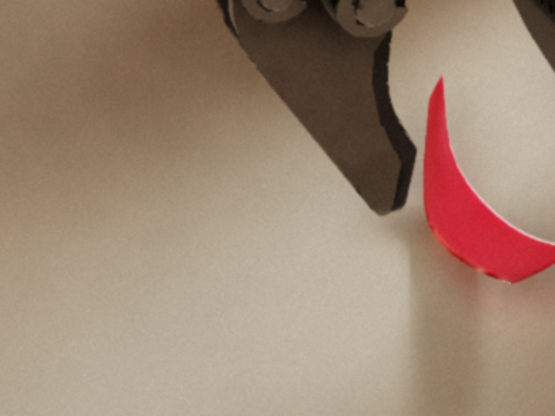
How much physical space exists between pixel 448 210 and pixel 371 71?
0.185 feet

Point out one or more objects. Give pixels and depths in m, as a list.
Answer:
- red strip (521, 257): 0.143 m

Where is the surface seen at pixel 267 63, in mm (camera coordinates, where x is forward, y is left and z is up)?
(105, 1, 18)

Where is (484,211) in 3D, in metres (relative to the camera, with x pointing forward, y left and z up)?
(0.157, -0.039, -0.001)

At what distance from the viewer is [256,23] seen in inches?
3.98

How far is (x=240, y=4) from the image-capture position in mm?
98

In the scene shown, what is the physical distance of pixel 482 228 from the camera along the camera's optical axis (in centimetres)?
15.4

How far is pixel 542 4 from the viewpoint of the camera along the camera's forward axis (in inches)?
5.53

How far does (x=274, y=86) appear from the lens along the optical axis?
0.354 feet

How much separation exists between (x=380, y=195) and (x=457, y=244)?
0.101ft

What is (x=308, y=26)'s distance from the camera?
0.338 ft

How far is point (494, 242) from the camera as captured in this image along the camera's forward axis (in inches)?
5.88

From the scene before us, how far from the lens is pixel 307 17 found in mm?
102
